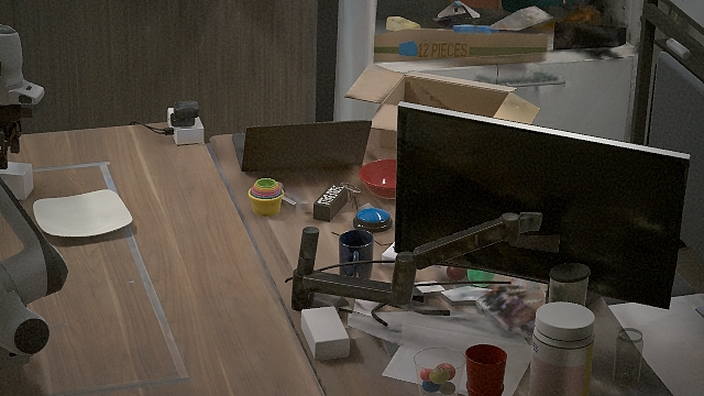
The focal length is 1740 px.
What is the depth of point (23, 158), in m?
4.372
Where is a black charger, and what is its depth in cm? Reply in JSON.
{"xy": [183, 110], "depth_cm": 442.2}
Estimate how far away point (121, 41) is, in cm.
567.6
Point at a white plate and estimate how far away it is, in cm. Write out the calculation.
Location: (54, 212)
Endpoints: (37, 222), (126, 208)
Size in pixels = sqrt((126 - 37)^2 + (222 - 208)^2) = 90 px
True size: about 21.0 cm
Depth = focal length * true size / size in pixels = 1740 * 21.0 / 90 = 406.0 cm
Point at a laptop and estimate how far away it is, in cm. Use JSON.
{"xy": [328, 144], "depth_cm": 438.2}
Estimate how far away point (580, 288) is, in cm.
354.9
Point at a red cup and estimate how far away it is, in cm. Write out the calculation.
Location: (477, 356)
Endpoints: (466, 370), (504, 370)
Size in pixels = 504 - 466 = 38 px
True size: about 7.5 cm
Depth = focal length * true size / size in pixels = 1740 * 7.5 / 38 = 343.4 cm
